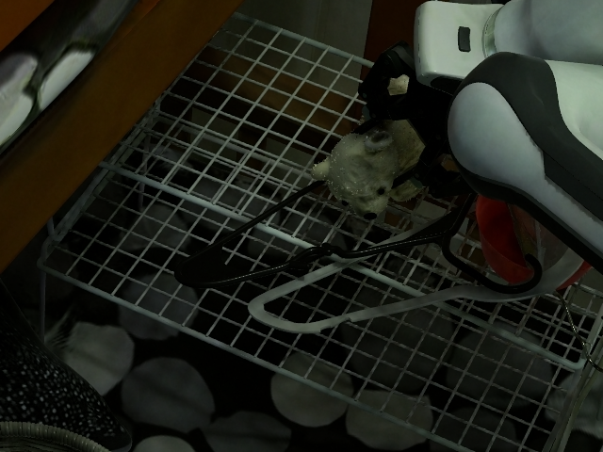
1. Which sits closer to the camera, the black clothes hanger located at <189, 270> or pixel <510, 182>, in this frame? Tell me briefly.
Should be pixel <510, 182>.
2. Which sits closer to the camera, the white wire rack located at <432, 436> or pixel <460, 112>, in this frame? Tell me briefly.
Should be pixel <460, 112>.
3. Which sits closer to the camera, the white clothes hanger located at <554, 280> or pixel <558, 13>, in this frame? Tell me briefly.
Should be pixel <558, 13>.
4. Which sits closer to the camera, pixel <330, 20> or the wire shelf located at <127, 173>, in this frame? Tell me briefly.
Should be the wire shelf located at <127, 173>.
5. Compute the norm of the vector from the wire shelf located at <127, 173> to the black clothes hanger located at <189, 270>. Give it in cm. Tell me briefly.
13.5 centimeters or so.
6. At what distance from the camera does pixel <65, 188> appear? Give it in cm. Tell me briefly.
About 106.5 centimeters from the camera.
